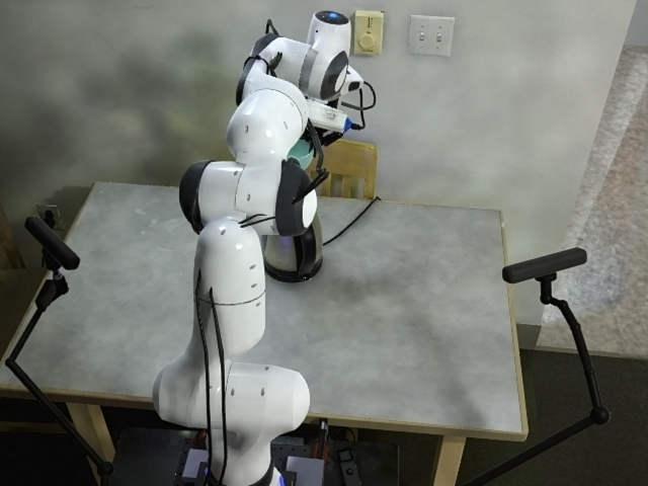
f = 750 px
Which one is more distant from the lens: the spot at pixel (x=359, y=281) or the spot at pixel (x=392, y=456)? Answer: spot at pixel (x=359, y=281)
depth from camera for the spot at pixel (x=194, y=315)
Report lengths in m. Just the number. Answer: 1.15
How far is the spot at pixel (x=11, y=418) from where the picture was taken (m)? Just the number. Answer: 2.50
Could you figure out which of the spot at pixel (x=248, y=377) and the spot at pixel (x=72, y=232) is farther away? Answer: spot at pixel (x=72, y=232)
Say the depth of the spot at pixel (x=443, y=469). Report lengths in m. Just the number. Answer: 1.90
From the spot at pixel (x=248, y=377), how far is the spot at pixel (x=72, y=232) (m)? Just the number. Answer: 1.08
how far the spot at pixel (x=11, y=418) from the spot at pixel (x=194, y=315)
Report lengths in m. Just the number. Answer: 1.67
